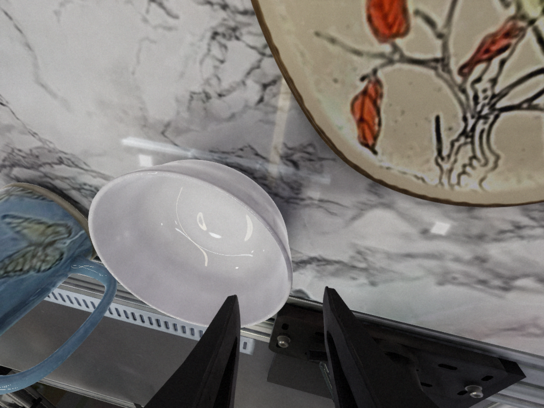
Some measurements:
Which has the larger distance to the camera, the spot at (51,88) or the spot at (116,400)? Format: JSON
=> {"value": "spot at (116,400)"}
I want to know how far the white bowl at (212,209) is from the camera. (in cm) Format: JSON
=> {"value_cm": 14.8}
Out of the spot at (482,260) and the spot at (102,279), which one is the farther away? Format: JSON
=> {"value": "spot at (102,279)"}
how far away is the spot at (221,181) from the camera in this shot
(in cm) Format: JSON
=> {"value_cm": 9.1}
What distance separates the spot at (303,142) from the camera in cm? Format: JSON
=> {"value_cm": 12.4}
